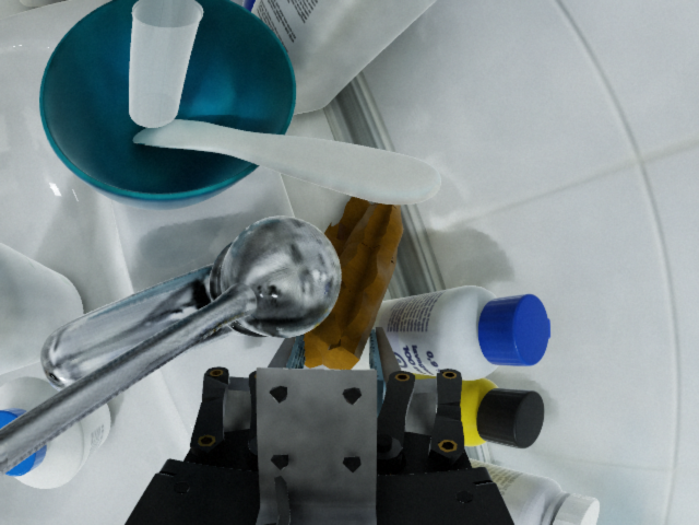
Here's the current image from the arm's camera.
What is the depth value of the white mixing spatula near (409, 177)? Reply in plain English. Relative to the camera, the white mixing spatula near (409, 177) sits at a depth of 88 mm.
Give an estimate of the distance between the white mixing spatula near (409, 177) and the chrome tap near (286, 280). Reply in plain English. Measured in 3D, the distance from the white mixing spatula near (409, 177) to the chrome tap near (286, 280) is 56 mm.
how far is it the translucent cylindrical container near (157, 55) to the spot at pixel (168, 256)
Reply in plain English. Taking depth into account, the translucent cylindrical container near (157, 55) and the spot at pixel (168, 256) are 114 mm apart.
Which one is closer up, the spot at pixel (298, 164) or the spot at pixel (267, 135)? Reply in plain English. In the depth comparison of the spot at pixel (298, 164) and the spot at pixel (267, 135), the closer one is the spot at pixel (298, 164).
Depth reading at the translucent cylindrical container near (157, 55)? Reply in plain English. The depth at the translucent cylindrical container near (157, 55) is 129 mm.
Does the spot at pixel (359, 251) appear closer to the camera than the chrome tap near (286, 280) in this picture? No
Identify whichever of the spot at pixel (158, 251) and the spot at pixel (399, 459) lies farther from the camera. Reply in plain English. Ranking the spot at pixel (158, 251) and the spot at pixel (399, 459) by depth, the farther comes out as the spot at pixel (158, 251).
